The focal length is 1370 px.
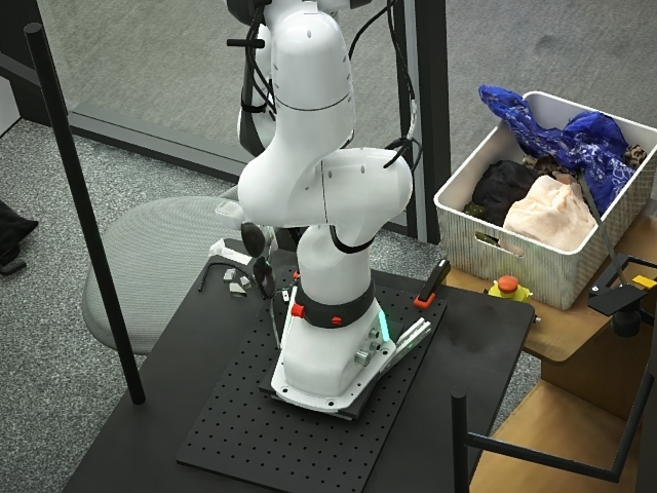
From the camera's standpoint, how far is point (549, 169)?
8.453 feet

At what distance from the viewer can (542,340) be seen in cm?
239.6

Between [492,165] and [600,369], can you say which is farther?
[600,369]

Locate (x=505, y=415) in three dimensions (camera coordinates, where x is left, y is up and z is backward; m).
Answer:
(-0.409, -0.390, -3.155)

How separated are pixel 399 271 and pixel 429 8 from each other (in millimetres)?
747

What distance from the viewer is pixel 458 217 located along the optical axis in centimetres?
243.4

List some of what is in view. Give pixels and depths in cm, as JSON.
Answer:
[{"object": "white basket", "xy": [472, 256], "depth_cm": 248.8}]

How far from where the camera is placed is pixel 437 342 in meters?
2.275

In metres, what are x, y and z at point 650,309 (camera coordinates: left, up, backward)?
(-0.662, -0.130, -2.806)

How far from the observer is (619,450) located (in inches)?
75.79

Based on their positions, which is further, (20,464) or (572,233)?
(20,464)

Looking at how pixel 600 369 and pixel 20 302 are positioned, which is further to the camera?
pixel 20 302

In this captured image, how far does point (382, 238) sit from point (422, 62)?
601 mm

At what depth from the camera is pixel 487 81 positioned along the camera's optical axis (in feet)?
13.330

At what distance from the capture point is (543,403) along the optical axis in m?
3.145

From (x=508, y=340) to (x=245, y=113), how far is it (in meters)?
0.574

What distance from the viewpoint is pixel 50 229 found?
3757 mm

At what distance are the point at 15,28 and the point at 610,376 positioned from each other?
6.366ft
